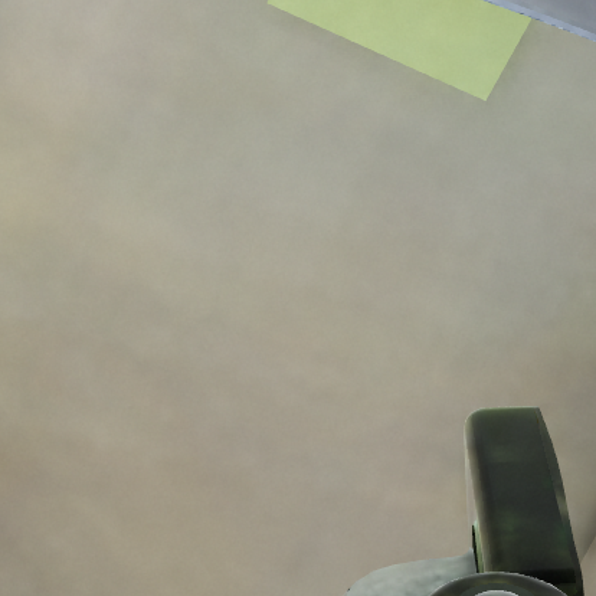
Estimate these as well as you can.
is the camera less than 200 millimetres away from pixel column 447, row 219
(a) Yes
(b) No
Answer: (b) No
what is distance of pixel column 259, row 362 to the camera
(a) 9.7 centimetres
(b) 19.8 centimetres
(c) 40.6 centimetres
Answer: (c) 40.6 centimetres
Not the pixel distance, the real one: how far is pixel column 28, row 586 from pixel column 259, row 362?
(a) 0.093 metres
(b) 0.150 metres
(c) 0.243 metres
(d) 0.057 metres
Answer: (a) 0.093 metres
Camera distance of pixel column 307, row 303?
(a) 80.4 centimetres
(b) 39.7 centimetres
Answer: (b) 39.7 centimetres
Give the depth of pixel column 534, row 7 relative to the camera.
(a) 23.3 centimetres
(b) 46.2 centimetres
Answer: (a) 23.3 centimetres
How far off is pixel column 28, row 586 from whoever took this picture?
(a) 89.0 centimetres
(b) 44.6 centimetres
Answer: (b) 44.6 centimetres
